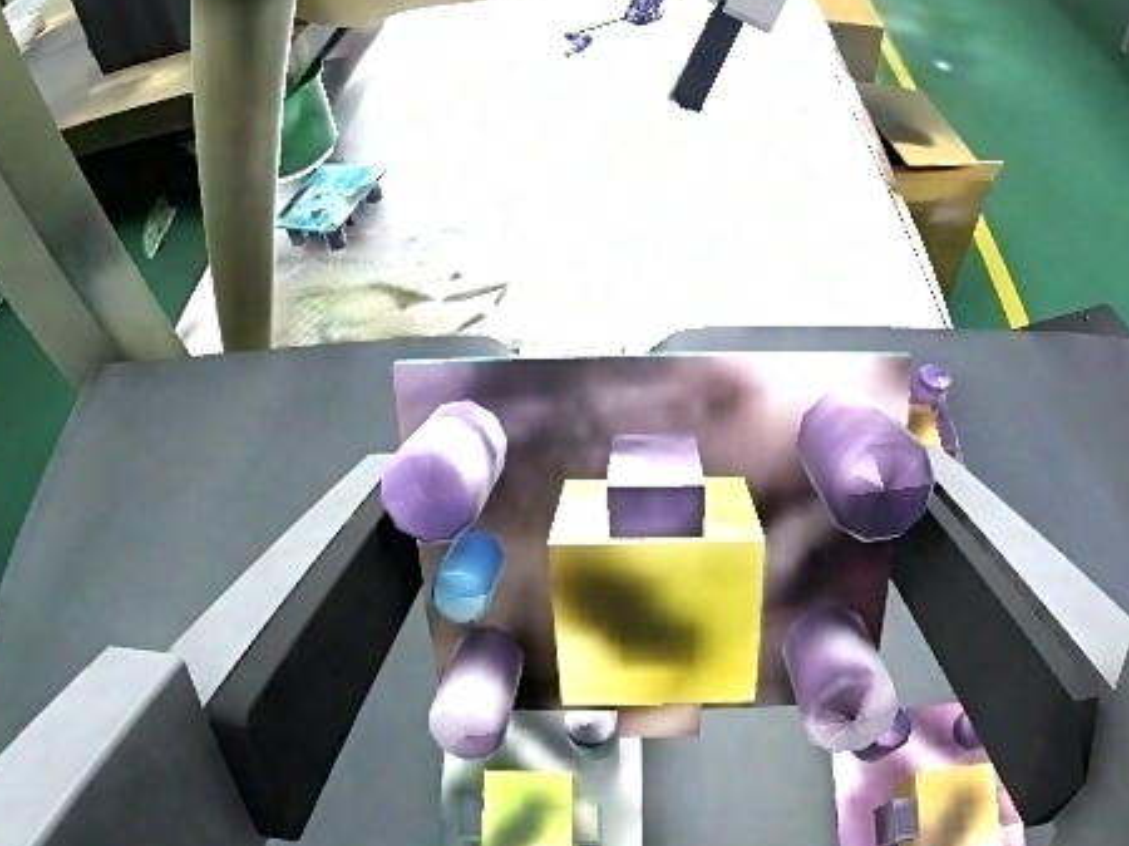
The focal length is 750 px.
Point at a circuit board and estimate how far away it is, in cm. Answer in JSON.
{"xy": [533, 535], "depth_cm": 7.8}
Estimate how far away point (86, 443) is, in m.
0.20
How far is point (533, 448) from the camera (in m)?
0.07
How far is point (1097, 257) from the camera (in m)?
1.47
